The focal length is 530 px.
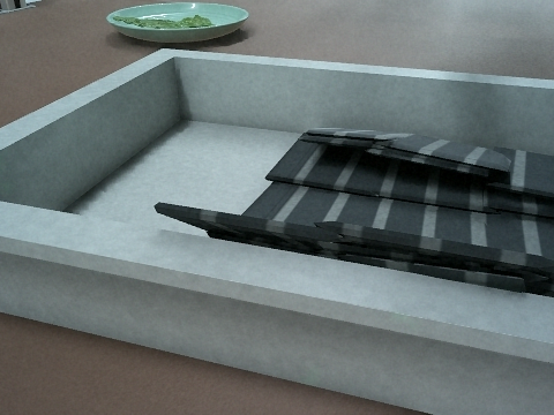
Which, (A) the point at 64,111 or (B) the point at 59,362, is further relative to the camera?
(A) the point at 64,111

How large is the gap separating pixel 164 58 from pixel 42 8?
0.591 meters

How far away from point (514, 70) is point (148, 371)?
0.551 meters

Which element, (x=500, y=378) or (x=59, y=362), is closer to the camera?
(x=500, y=378)

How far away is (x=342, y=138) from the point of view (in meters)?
0.341

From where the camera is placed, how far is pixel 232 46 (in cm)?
70.3

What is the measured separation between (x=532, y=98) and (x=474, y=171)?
0.350 ft

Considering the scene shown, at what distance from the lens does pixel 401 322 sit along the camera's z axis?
16.5 cm

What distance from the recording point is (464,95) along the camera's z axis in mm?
377

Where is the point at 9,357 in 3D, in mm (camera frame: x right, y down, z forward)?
(-114, 64, 227)

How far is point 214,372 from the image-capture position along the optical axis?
0.219m

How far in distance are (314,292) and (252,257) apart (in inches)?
1.13

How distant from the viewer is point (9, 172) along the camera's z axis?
27.9 cm

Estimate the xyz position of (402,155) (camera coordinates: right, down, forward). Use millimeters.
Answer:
(75, -31, 315)

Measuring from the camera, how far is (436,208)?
30.8 cm

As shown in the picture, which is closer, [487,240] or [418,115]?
[487,240]

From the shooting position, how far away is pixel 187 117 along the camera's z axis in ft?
1.491
